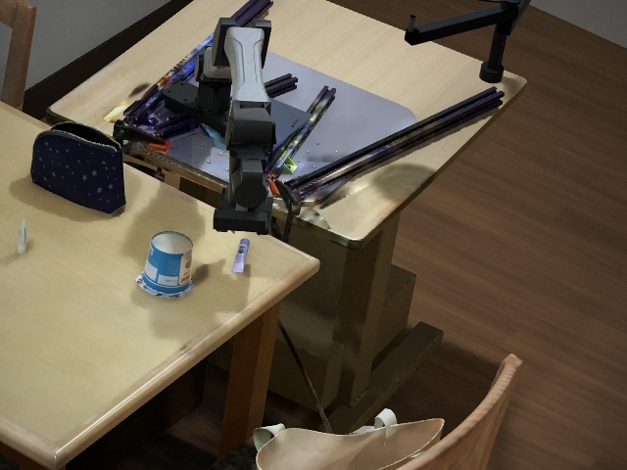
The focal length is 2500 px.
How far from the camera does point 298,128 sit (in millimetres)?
4800

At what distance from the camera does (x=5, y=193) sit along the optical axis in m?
4.519

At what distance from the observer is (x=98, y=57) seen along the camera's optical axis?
628.2cm

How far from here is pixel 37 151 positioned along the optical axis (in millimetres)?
4519

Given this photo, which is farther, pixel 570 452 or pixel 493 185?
pixel 493 185

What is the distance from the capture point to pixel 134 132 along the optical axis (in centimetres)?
470.7

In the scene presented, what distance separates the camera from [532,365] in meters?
5.597

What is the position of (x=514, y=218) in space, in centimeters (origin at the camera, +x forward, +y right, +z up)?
(608.2, 49.0, 3.9)

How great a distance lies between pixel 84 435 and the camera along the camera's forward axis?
3.992 metres

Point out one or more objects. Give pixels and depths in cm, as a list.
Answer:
- dark blue purse (89, 152): 446.7 cm
- blue cup (162, 281): 430.8 cm
- chair (472, 452): 414.6 cm

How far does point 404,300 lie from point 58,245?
3.958 ft

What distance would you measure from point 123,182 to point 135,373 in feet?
1.569

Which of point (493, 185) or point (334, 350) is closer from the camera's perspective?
point (334, 350)

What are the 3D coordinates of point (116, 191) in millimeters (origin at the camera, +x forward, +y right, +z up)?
(4484, -355, 78)

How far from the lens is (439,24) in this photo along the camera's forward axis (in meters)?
4.297

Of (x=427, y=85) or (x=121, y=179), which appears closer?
(x=121, y=179)

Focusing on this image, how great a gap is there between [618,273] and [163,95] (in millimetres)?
1574

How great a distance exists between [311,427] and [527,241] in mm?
957
